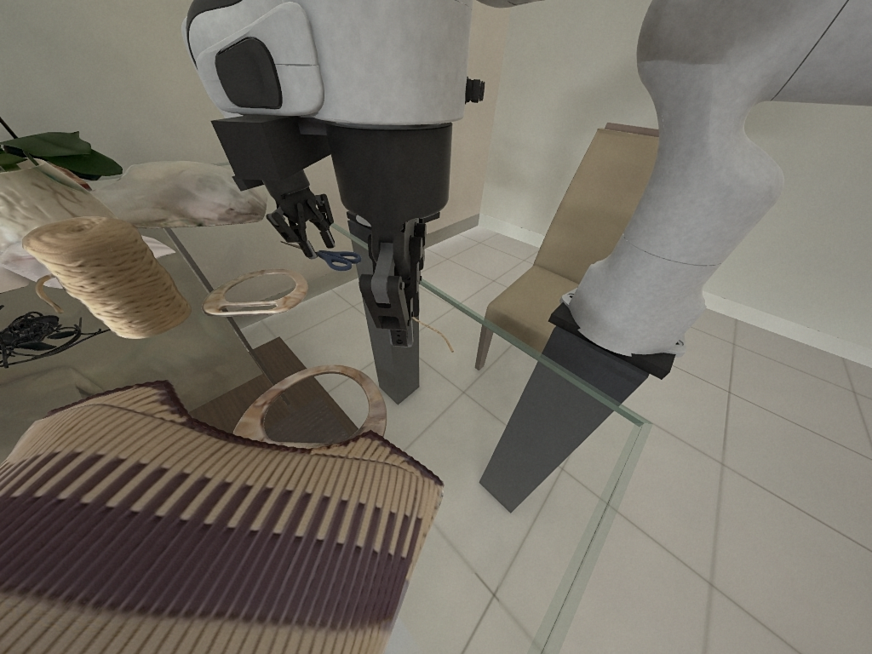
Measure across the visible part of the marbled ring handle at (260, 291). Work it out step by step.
Real size ≈ 16.9 cm
Edges: (207, 294), (307, 289)
Size in the image = sqrt((307 - 207)^2 + (294 - 289)^2) = 100 px
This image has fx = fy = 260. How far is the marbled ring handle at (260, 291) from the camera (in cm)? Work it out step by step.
Distance from the camera = focal length * real size / size in the image = 260 * 16.9 / 100 = 43.9 cm
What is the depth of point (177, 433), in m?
0.185
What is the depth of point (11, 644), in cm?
10.1
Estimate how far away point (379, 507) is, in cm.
18.0
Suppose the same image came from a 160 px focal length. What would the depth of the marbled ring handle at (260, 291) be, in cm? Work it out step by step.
Distance from the camera = focal length * real size / size in the image = 160 * 16.9 / 100 = 27.0 cm
